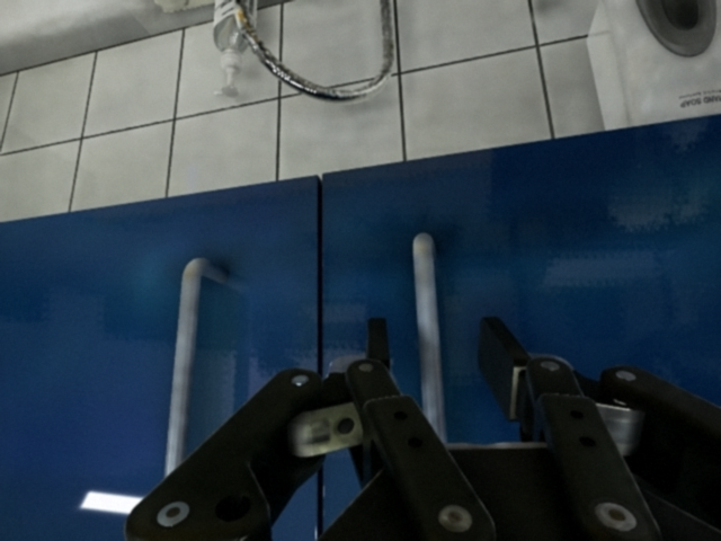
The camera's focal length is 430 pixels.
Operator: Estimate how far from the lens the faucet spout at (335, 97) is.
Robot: About 53.0 cm
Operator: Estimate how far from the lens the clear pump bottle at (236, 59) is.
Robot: About 67.5 cm
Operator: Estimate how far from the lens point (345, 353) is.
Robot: About 20.1 cm
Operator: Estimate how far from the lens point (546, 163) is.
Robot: About 20.0 cm
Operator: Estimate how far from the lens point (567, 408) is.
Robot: About 9.7 cm
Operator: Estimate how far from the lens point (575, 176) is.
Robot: About 19.6 cm
